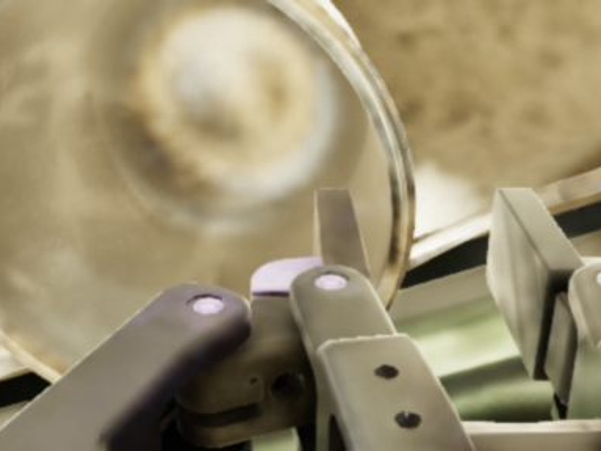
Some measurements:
Prompt: Depth to the spot at column 41, row 257, please. Measure in inches.
Response: About 8 in.

Prompt: The spot at column 284, row 209 — depth? Measure in inches.
Response: Roughly 10 in from the viewpoint.

Prompt: How far is the spot at column 183, row 328 located from the spot at column 478, row 3? Measure in inches.
Response: Straight line: 6 in.

